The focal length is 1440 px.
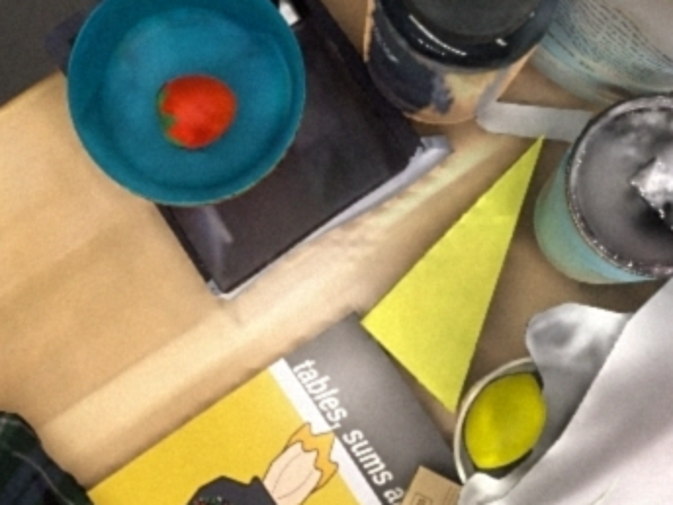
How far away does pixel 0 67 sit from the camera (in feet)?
6.206

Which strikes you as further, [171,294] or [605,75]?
[171,294]

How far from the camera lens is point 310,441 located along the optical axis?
0.846 metres

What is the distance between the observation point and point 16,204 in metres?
0.863

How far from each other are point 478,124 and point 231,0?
181mm

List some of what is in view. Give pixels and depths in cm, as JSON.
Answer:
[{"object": "yellow-green triangular block", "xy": [441, 294], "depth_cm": 82.6}]

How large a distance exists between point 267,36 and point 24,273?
213mm

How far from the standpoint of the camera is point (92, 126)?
767 mm

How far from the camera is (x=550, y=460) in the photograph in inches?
28.49

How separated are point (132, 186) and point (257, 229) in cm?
8.9

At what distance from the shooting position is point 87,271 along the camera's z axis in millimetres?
861

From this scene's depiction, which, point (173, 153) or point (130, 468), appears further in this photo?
point (130, 468)

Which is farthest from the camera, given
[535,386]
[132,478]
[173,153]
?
[132,478]

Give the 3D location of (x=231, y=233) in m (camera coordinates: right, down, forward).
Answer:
(-0.059, -0.010, 0.807)

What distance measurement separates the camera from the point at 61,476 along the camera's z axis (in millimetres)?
844

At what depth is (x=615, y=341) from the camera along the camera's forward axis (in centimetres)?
73.8

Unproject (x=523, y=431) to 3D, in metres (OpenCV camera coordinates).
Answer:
(0.094, 0.090, 0.726)

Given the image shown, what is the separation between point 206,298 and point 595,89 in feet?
0.847
